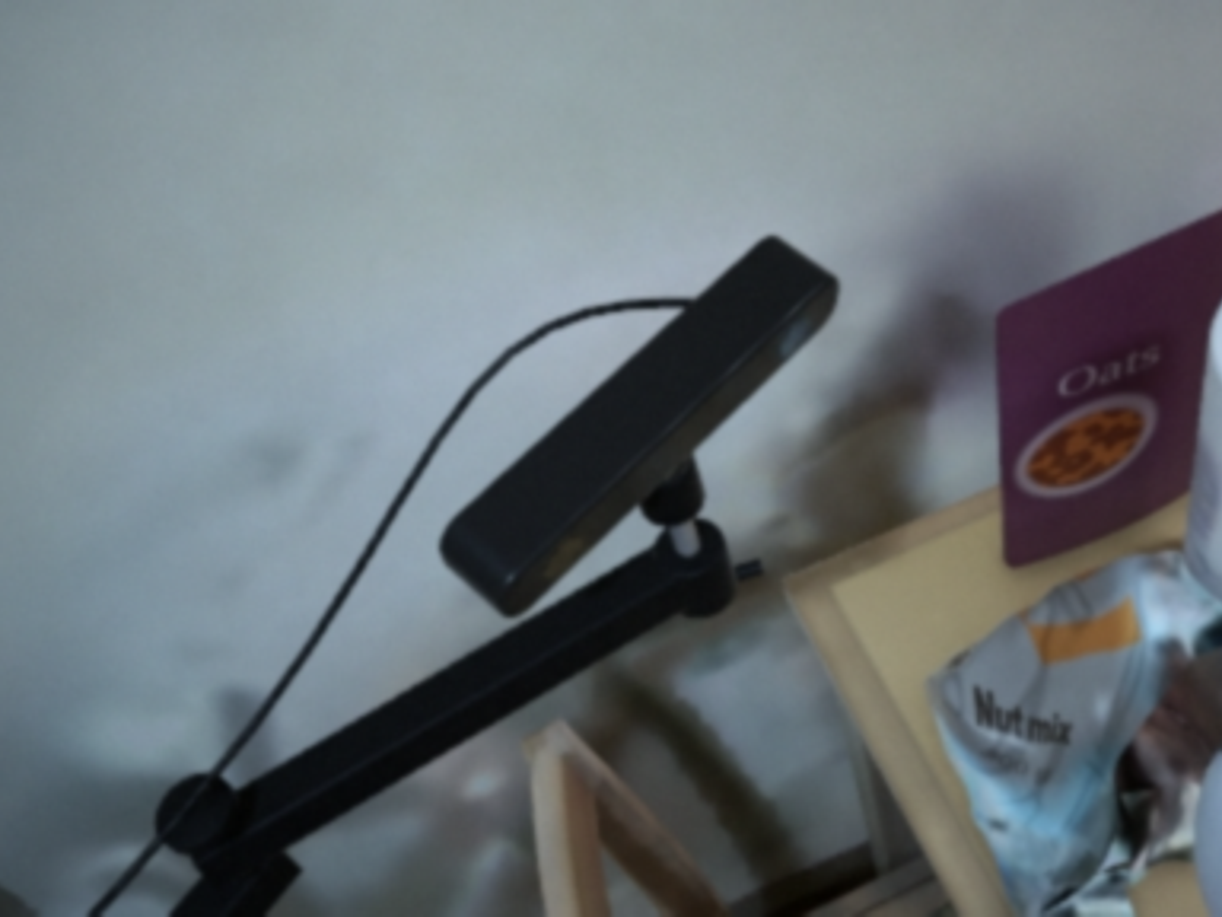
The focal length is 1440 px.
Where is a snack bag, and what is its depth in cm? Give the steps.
Pixel: (1099, 673)
Endpoints: (1053, 589), (1169, 859)
Apparent size = √((1169 - 1053)² + (859 - 589)²) = 294 px
Real size ≈ 18.2 cm
Distance = focal length · real size / apparent size = 1440 · 18.2 / 294 = 89.1 cm
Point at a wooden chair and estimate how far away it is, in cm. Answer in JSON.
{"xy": [580, 829], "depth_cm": 89.6}
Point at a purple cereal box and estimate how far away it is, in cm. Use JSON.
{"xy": [1099, 345], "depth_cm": 89.5}
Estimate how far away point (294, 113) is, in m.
0.761
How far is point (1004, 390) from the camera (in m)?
0.897
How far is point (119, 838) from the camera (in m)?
1.152
